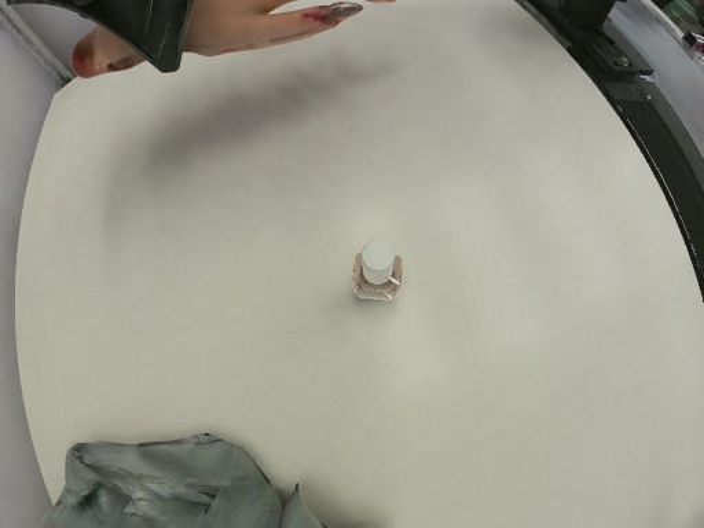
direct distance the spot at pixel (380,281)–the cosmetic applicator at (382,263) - 0.8 inches
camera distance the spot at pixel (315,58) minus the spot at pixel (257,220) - 1.6 inches
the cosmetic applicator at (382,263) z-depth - 5.2 inches
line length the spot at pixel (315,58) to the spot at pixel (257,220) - 6.8 inches
